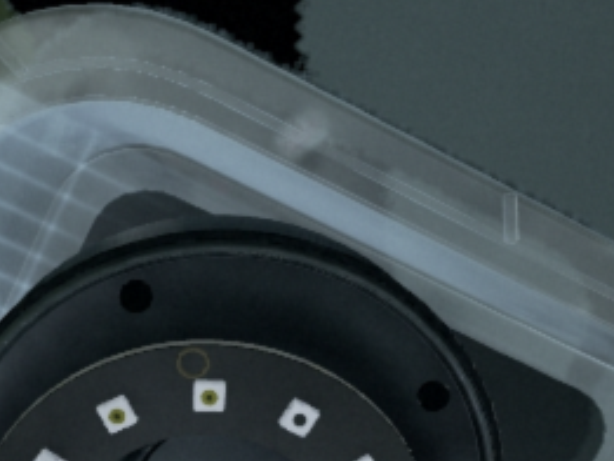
**Question:** Camera-to-spot at (377, 12) range? In m, please.
**Answer:** 0.115

**Question:** Which is more close to camera, the spot at (483, 88) or the spot at (354, 433)?
**Answer:** spot at (354, 433)

**Question:** Straight-line distance, the spot at (483, 88) to the spot at (598, 71)? In m, please.
**Answer:** 0.016

**Question:** Check if the spot at (161, 238) is closer to camera than the spot at (598, 71).
**Answer:** Yes

**Question:** does the camera sit more than 0.2 m from the spot at (125, 412)
**Answer:** No

**Question:** Estimate how far the spot at (354, 433) lies from the spot at (161, 238) in the physical scene. In m, please.
**Answer:** 0.032

**Question:** Check: the spot at (196, 318) nearer than 0.04 m to camera?
**Answer:** No

